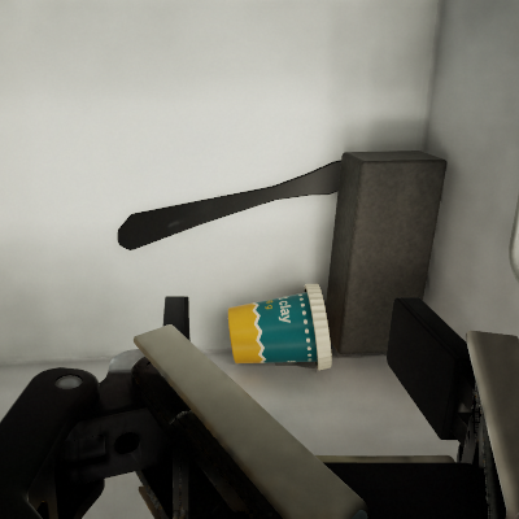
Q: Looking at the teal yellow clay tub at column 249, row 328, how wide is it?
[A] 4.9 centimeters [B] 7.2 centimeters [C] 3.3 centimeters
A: [A]
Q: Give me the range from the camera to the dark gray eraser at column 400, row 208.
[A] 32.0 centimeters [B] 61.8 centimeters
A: [A]
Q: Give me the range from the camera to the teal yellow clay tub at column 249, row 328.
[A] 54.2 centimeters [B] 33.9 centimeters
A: [B]
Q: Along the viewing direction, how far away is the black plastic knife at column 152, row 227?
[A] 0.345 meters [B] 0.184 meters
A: [A]
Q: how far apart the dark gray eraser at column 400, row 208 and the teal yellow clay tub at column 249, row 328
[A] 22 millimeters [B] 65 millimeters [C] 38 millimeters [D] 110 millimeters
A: [D]
